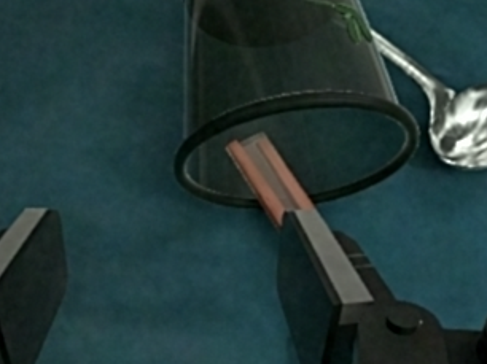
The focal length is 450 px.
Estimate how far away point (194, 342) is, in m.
0.186
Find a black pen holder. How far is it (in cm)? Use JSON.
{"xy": [260, 7], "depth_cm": 15.4}
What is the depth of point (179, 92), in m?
0.237
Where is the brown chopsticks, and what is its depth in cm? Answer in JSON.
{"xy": [252, 159], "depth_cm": 20.3}
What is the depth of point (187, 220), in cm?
20.9
